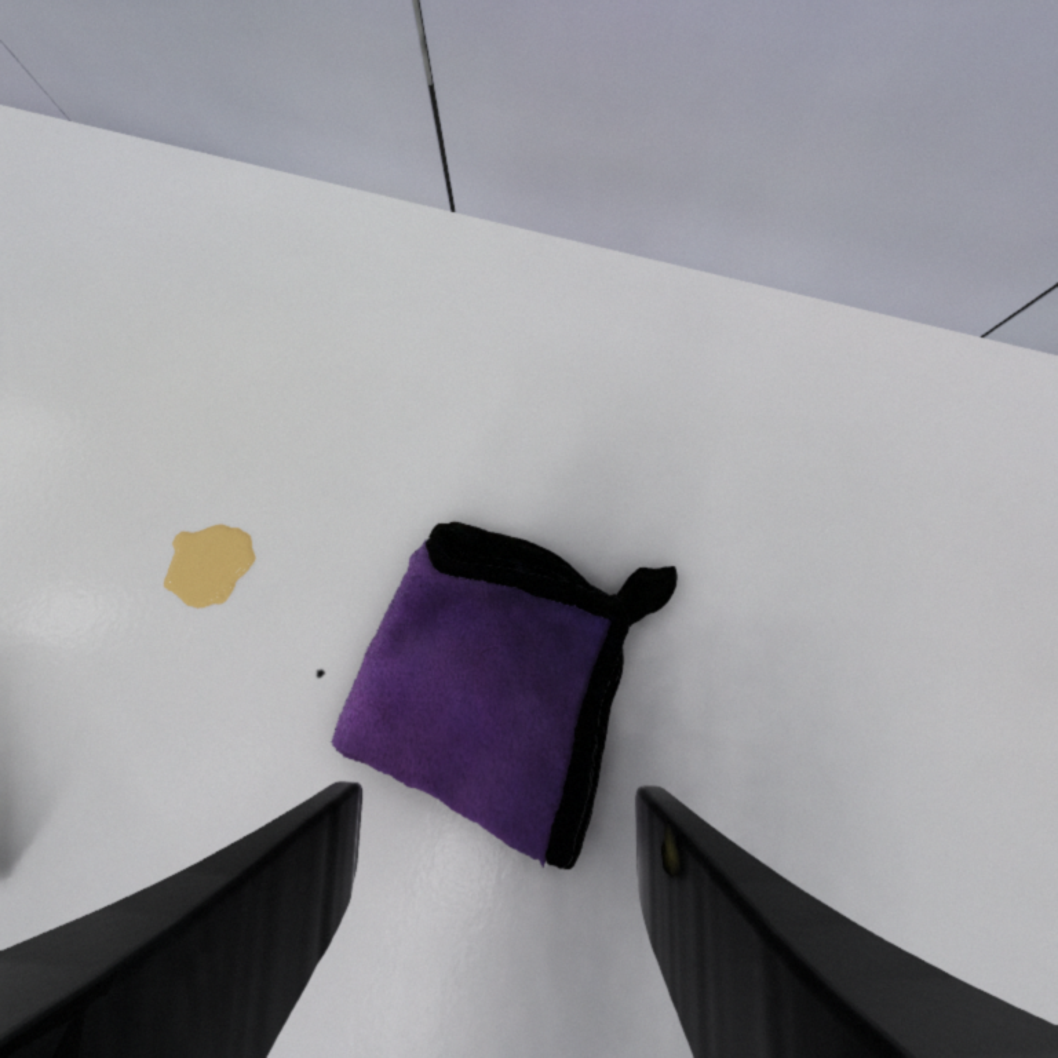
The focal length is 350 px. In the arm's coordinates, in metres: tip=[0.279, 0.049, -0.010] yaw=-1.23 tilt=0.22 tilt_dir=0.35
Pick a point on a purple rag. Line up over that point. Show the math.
Purple rag: at (507, 642)
Going straight down, the gripper lands at: (514, 746)
Error right in the image ~ -0.004 m
Error up in the image ~ 0.041 m
Image right, in the arm's axes = (cos(yaw), sin(yaw)) = (cos(-1.23), sin(-1.23)) = (0.334, -0.942)
Image up, in the arm's axes = (-sin(yaw), cos(yaw)) = (0.942, 0.334)
Move = error right * image right + error up * image up = -0.004 * (0.334, -0.942) + 0.041 * (0.942, 0.334) = (0.037, 0.017) m
New position = tip + move = (0.279, 0.049) + (0.037, 0.017) = (0.316, 0.066) m
Length of the move = sqrt(0.037**2 + 0.017**2) = 0.041 m
Already lined up (within 0.02 m)? 0.041 >= 0.02, so no
